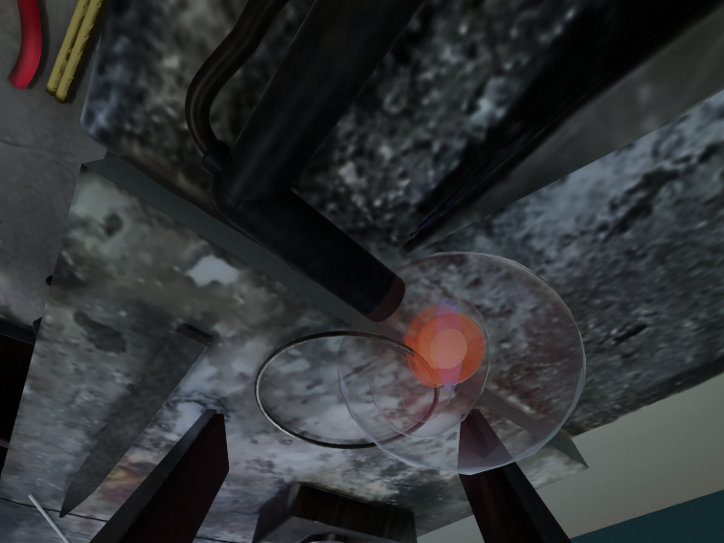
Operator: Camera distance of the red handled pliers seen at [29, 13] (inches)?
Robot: 7.9 in
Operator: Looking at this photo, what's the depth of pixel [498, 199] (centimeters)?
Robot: 6.0 cm
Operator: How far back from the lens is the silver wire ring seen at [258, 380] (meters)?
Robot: 0.091 m
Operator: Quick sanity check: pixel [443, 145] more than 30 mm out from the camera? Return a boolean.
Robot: true
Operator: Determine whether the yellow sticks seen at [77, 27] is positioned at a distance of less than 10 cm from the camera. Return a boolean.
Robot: false
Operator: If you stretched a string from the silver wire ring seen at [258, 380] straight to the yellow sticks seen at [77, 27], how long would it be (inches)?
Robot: 11.7 in
